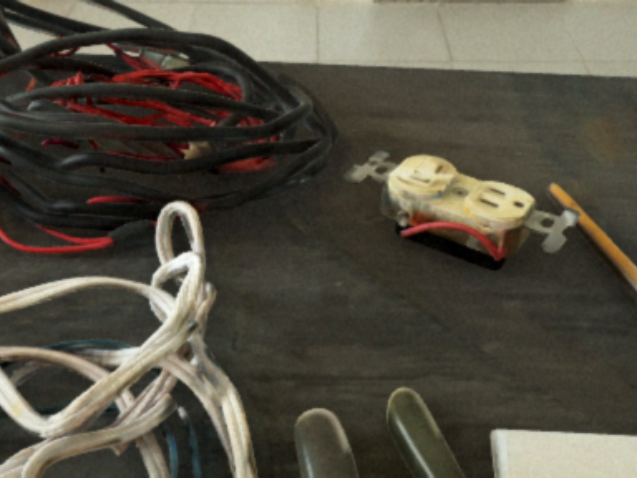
Question: Let me know the depth of the beige duplex outlet seen at (425,213). Answer in centimetres.
Answer: 36 centimetres.

Question: What's the z-distance of the white cord seen at (125,424) from the camera in centimetres?
Answer: 28 centimetres.

Question: Please estimate how far the white cord seen at (125,424) lies from the beige duplex outlet seen at (425,213). Answer in centimetres.
Answer: 16 centimetres.

Question: Tell me how far into the scene the black cable coil seen at (40,121) sits, measured from the camera. Answer in centimetres.
Answer: 36 centimetres.

Question: Kindly provide the distance between the black cable coil seen at (40,121) and pixel (269,125). Answer in centimetres.
Answer: 11 centimetres.

Question: I want to know how far pixel (496,248) is from pixel (50,286). Answer in centimetres.
Answer: 20 centimetres.

Question: Distance of pixel (496,248) from the lens in centimetres?
Answer: 35 centimetres.

Question: Find the real distance, not the image one, between pixel (209,357) and pixel (130,75). Answer in centimetres.
Answer: 20 centimetres.

